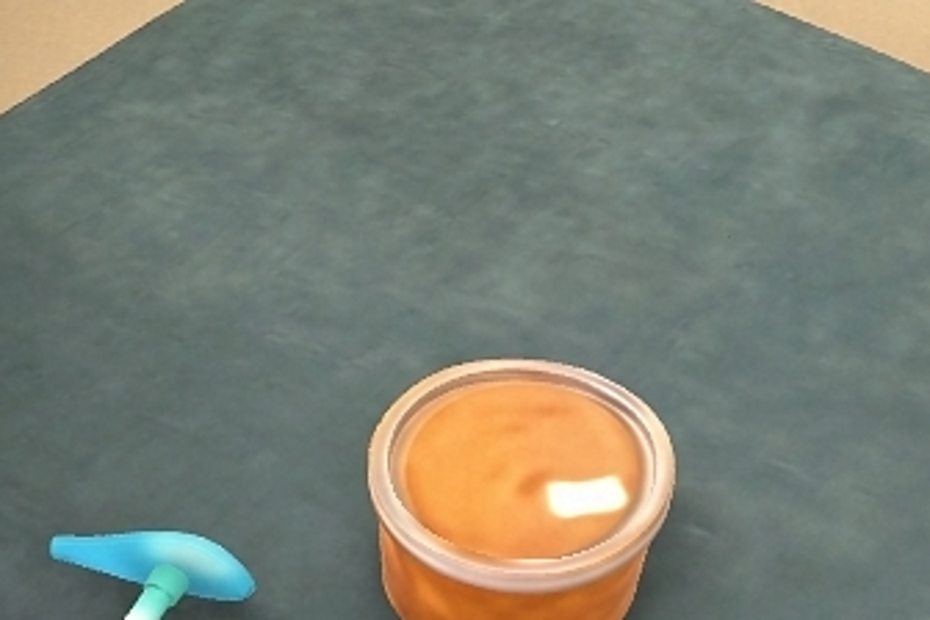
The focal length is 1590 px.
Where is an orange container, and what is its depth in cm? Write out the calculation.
Pixel: (549, 615)
Edge pixels: (384, 590), (625, 612)
Apparent span = sqrt((625 - 384)^2 + (612 - 590)^2) = 242 px
Actual span: about 7.8 cm
Depth = focal length * actual span / apparent span = 1590 * 7.8 / 242 = 51.2 cm
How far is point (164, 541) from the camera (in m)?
0.468
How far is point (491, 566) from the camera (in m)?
0.462
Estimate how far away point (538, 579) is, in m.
0.462
